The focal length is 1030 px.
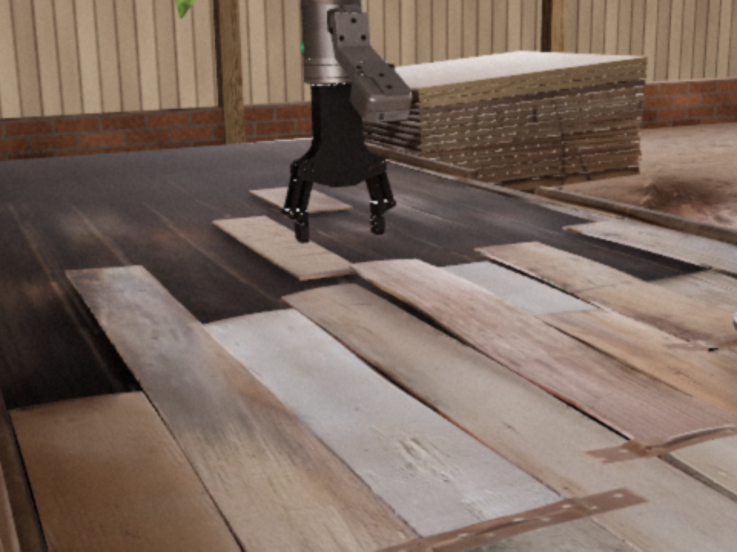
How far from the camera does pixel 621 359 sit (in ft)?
2.248

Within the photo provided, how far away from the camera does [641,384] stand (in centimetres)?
64.9

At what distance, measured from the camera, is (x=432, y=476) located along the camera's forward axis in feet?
1.708

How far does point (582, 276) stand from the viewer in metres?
0.897

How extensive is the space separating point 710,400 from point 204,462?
301 millimetres

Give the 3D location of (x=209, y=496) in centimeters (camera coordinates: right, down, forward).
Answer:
(-7.8, 10.8, 50.3)

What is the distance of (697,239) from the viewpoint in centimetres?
101.9

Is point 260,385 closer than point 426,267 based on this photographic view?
Yes

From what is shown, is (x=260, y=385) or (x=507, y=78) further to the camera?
(x=507, y=78)

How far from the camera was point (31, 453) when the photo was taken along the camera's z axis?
1.802 ft

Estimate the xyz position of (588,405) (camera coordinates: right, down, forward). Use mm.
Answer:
(128, 76, 604)

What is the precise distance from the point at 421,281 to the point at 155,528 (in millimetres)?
423

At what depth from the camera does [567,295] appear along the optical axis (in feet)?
2.813

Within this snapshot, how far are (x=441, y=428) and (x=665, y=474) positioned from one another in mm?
125

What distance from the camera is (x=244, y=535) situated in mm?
466

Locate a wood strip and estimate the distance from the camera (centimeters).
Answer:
(461, 302), 79.6 centimeters

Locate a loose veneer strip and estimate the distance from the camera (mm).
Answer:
(301, 264), 976 mm

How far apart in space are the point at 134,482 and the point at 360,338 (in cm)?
26.2

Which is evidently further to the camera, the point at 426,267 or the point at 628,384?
the point at 426,267
